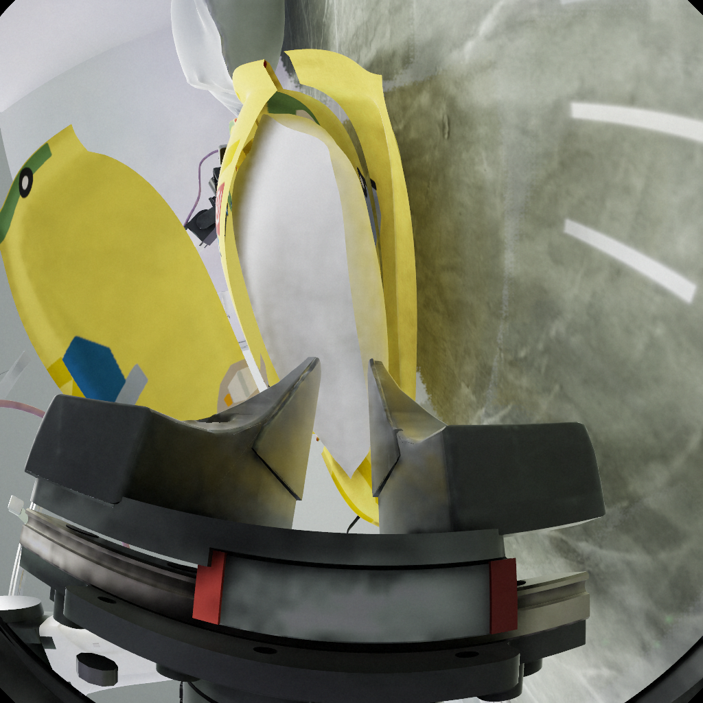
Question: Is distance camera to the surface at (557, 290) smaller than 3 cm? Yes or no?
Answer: no

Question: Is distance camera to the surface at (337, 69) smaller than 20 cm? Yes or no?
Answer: yes

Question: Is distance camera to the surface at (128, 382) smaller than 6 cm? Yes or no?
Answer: no

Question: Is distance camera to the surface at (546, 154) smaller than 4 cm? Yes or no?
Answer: no

